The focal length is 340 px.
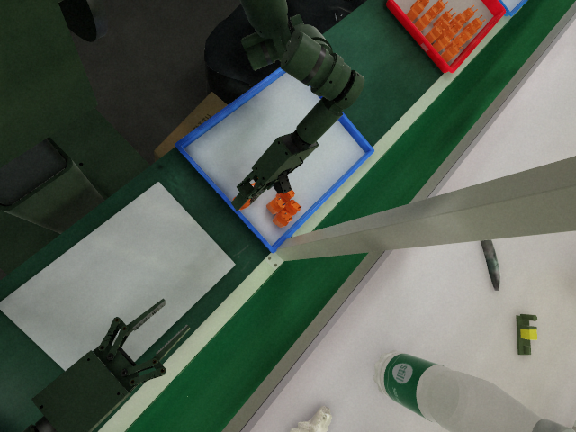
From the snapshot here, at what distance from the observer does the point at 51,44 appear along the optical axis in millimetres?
354

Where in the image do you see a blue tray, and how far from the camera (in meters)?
[352,131], 0.997 meters

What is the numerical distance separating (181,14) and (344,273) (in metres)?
1.550

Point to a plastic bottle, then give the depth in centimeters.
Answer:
(428, 383), 33.6 centimeters

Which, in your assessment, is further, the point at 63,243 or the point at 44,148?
the point at 63,243

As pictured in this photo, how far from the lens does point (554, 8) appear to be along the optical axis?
1487 mm

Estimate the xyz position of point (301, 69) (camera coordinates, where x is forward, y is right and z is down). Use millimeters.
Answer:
(468, 19, -202)

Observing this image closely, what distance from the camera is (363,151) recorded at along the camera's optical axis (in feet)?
3.312

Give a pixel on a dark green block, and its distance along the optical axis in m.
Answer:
(523,341), 0.505 m

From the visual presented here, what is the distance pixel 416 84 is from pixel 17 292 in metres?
1.231

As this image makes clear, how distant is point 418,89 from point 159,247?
3.136ft

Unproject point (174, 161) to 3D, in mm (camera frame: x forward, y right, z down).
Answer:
(831, -279, -133)

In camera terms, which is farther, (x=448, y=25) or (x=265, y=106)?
(x=448, y=25)

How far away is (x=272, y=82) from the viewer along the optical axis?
0.950 m

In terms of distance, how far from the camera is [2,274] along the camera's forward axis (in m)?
1.281

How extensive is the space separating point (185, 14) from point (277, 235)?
1.430 meters

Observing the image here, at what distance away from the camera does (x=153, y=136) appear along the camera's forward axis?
5.092 feet

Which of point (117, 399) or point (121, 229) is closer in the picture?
point (117, 399)

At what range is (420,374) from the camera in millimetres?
349

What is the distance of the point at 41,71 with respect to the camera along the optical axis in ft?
1.227
